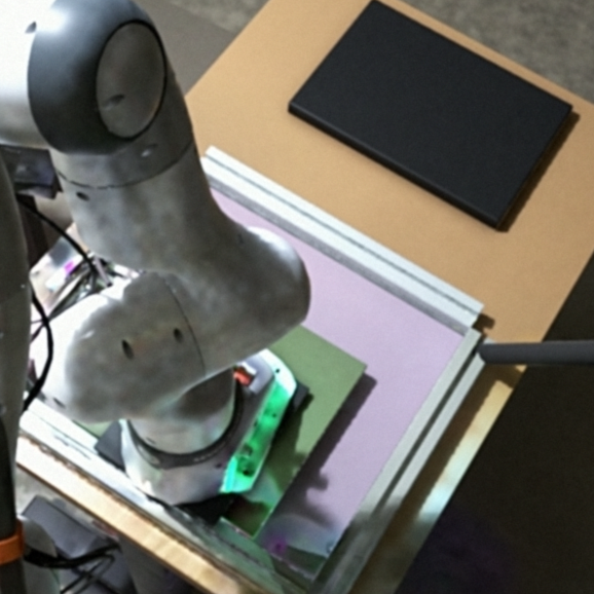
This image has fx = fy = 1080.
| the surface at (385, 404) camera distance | 1.35 m |
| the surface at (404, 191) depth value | 1.50 m |
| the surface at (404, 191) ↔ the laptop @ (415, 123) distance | 0.10 m |
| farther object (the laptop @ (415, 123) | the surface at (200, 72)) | The surface at (200, 72) |
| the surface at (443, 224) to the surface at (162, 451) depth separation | 0.37 m |
